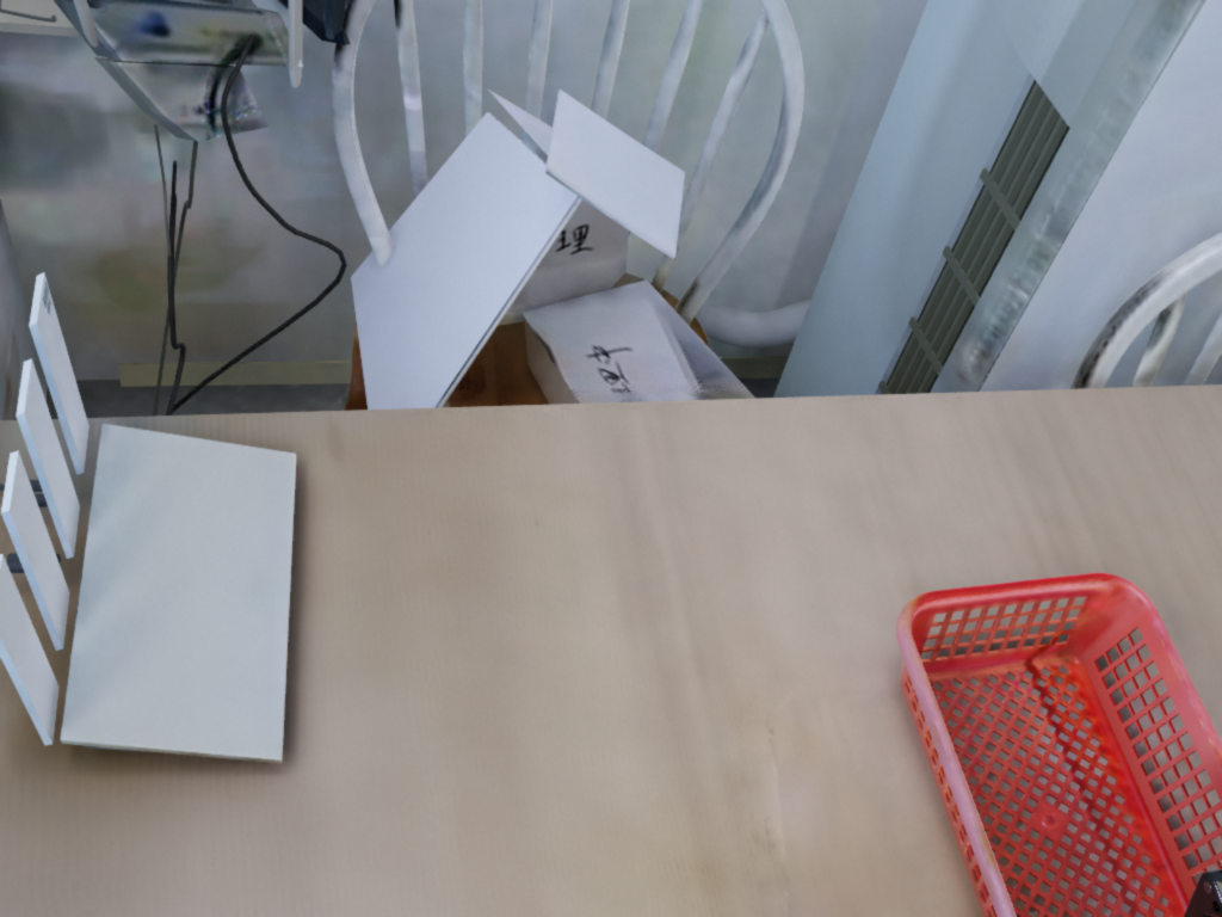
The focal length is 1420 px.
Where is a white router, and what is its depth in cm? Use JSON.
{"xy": [189, 555], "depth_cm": 90.7}
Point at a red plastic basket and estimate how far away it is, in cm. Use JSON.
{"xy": [1103, 632], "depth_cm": 97.7}
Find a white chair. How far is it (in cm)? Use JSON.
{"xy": [794, 117], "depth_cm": 133.2}
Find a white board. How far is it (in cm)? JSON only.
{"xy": [430, 272], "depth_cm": 133.0}
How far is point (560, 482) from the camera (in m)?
1.026
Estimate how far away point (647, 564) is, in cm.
99.7
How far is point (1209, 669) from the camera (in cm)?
101.6
